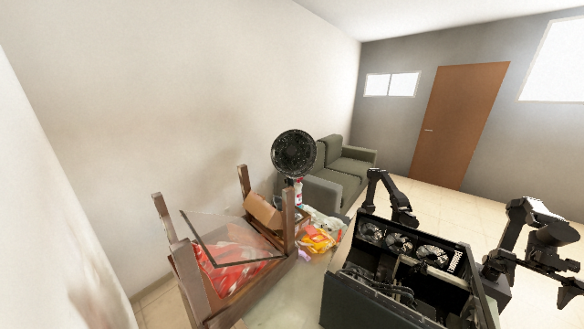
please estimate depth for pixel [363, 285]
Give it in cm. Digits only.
57.3

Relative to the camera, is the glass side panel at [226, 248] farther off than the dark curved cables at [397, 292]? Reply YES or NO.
YES

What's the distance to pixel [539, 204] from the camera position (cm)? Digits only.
68.7

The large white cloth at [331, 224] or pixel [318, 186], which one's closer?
large white cloth at [331, 224]

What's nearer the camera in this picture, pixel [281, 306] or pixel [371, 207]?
pixel [281, 306]

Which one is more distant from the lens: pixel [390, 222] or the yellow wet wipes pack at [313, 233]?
yellow wet wipes pack at [313, 233]

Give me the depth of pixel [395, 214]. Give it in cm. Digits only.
90.2

